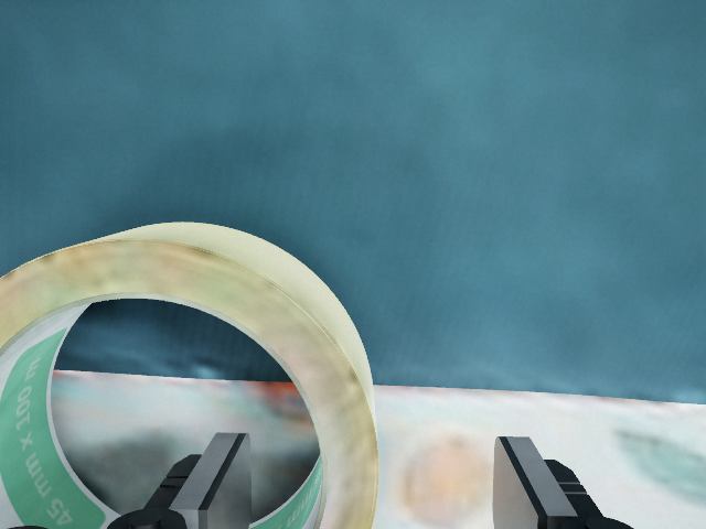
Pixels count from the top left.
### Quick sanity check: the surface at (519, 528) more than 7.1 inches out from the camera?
no

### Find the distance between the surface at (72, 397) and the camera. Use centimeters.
It's roughly 18.6 centimeters from the lens.

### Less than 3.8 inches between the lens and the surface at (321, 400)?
no

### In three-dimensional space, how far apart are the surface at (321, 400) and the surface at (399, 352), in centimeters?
Best guess: 4.8 centimeters.

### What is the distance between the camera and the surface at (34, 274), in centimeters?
I'd estimate 13.8 centimeters.

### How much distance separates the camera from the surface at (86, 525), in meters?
Estimated at 0.178 meters.

